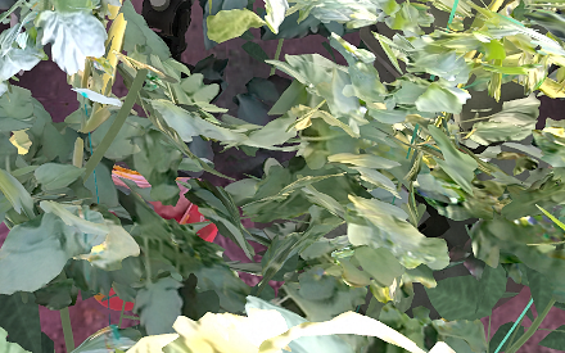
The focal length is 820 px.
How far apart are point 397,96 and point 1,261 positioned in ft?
1.354

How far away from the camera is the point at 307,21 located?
1.711m

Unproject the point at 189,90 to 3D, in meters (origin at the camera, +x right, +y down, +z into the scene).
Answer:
(-0.116, -0.107, 1.015)

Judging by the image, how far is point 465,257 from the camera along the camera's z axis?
1.539m

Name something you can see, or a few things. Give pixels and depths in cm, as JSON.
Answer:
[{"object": "green tomato plant", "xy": [13, 51], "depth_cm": 69.1}]

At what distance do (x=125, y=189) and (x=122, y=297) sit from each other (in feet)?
1.858

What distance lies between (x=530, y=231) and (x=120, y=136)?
53.8 cm

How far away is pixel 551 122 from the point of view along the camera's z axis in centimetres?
105.9

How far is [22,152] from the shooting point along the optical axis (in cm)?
94.4

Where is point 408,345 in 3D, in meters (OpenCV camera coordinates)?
(0.071, 0.095, 0.467)

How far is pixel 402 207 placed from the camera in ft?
3.081

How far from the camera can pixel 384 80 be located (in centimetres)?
150.6

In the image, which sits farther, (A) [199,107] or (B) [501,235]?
(B) [501,235]

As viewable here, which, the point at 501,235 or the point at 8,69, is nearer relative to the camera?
the point at 8,69

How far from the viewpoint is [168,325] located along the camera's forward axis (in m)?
0.935

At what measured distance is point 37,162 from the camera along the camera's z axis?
1088mm

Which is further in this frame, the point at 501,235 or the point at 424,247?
the point at 501,235

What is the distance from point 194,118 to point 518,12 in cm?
37.2
